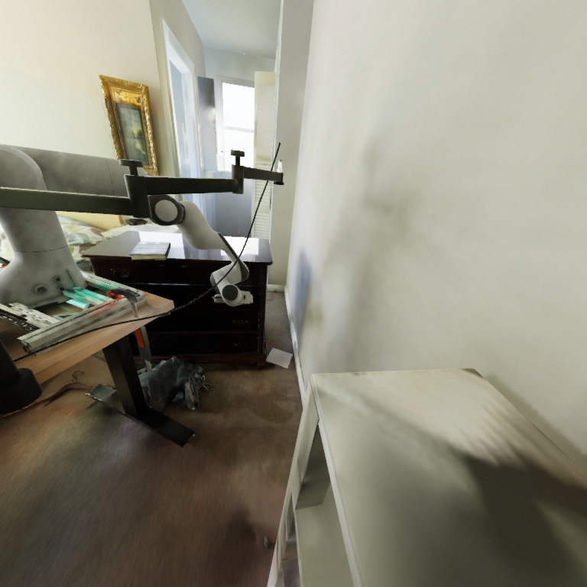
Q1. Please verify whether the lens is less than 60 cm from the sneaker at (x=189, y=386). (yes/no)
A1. No.

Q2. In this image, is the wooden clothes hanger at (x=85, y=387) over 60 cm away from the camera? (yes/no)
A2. Yes.

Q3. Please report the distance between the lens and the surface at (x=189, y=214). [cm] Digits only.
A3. 83

